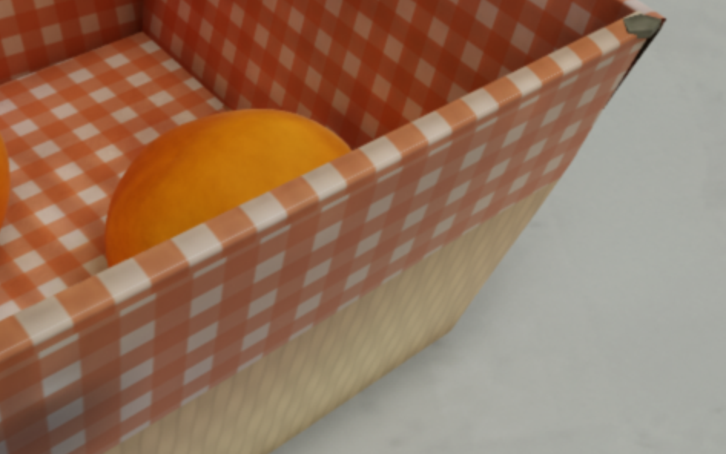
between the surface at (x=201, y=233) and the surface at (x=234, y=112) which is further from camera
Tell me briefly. The surface at (x=234, y=112) is the more distant one.
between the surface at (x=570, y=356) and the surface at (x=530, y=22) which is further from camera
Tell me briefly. The surface at (x=570, y=356) is the more distant one.
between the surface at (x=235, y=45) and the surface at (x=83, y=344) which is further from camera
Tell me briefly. The surface at (x=235, y=45) is the more distant one.
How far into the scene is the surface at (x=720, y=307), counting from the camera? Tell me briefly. It's 11 inches away.
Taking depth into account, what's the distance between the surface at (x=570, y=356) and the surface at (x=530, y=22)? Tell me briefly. Roughly 3 inches in a straight line.
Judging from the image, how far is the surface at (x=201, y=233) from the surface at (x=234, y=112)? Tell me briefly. ~3 inches
